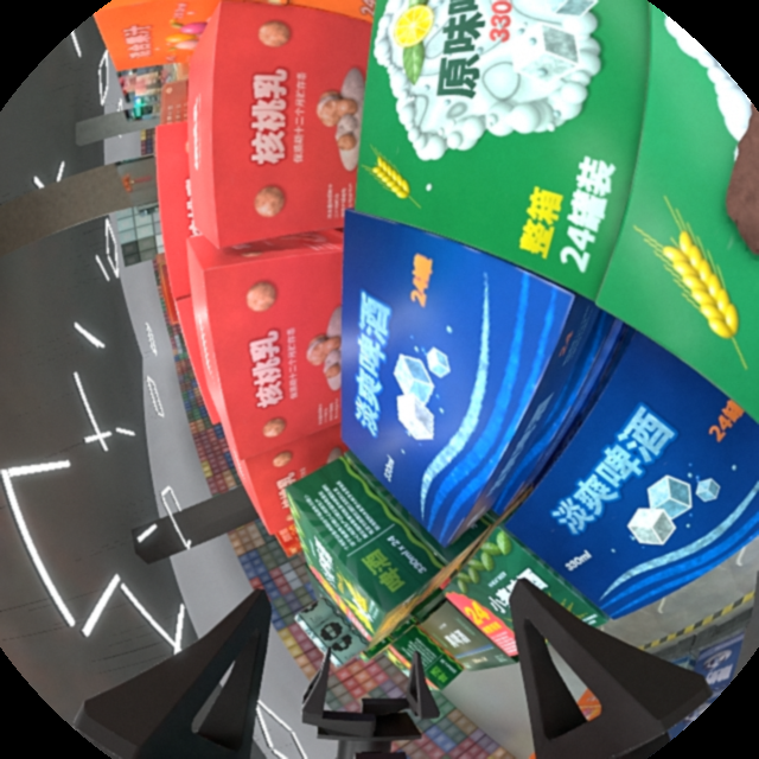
Q1. How should I move — left/right, up/down — so the gripper aims at the spot at pixel 735,378?
A1. 187 millimetres right and 74 millimetres up.

Q2. Compute the distance between the fingertips and the spot at pixel 540,63.
A2. ~305 millimetres.

Q3. To aim straight at the spot at pixel 410,165, how far up or down in the end effector's frame should the gripper travel?
A3. 214 millimetres up.

